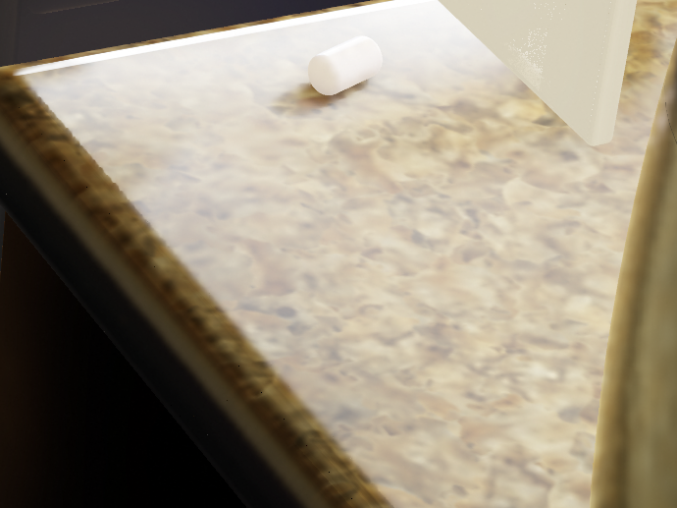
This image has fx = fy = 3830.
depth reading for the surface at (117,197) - 4 feet
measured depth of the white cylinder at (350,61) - 5 feet
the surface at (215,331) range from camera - 4 feet
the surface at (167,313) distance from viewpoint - 4 feet
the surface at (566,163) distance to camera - 4 feet
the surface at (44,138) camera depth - 4 feet
